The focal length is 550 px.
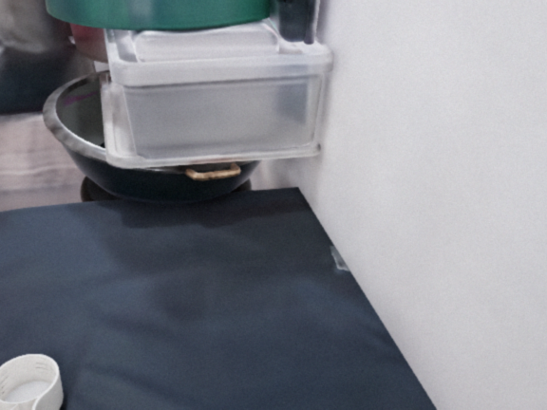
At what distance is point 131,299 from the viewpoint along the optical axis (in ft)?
2.26

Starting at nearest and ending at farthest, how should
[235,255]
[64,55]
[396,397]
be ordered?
[396,397] < [235,255] < [64,55]

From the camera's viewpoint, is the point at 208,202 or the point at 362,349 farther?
the point at 208,202

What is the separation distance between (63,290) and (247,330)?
0.24 metres

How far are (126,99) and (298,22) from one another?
0.25 m

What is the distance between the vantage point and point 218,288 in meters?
0.72

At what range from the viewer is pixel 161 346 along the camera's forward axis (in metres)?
0.63

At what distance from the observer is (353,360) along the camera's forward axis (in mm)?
625

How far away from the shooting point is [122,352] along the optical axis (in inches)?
24.32

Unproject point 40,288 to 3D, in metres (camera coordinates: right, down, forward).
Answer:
(-0.288, 0.104, 0.697)

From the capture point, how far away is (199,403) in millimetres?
566

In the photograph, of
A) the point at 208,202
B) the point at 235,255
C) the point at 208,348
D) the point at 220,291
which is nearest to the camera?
the point at 208,348

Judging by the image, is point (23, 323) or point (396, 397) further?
point (23, 323)

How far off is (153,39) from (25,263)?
335mm

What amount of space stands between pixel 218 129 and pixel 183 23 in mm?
143

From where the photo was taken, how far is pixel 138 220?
83.4 centimetres

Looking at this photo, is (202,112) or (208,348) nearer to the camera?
(208,348)

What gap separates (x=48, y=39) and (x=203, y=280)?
666 millimetres

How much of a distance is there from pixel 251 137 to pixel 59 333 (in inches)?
13.68

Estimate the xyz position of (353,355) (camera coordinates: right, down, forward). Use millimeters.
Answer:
(92, 173, 631)

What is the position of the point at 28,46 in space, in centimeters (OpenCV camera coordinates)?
(-47.3, -30.5, 108.8)

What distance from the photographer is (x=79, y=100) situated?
1.03m

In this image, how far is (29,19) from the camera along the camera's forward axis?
3.506 ft
